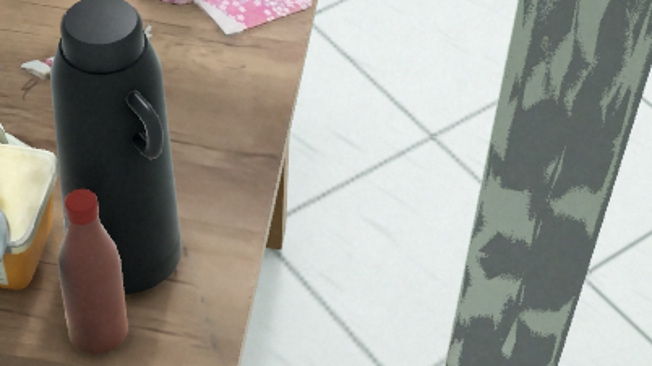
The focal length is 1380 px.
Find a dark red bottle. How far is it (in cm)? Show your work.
Position in the image: (91, 277)
Opposite edges: (58, 275), (121, 268)
Apparent span = √((121 − 58)² + (275 − 268)²) = 63 px
Real span ≈ 5.4 cm
Distance = focal length × real span ÷ apparent span = 1380 × 5.4 ÷ 63 = 118.3 cm
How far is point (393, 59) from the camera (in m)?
2.652
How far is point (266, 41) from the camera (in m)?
1.526
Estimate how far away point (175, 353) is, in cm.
125.2
